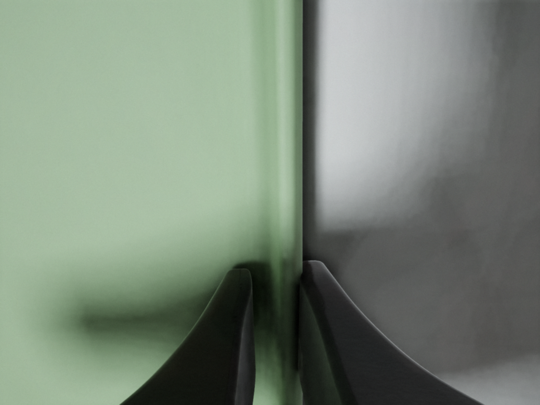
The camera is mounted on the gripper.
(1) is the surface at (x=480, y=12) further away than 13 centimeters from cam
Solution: no
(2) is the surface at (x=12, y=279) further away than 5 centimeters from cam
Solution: yes
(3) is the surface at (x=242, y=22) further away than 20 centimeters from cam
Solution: no
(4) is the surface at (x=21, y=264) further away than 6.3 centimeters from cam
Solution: yes
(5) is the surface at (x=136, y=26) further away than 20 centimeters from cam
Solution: no
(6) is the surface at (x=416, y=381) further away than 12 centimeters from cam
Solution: no
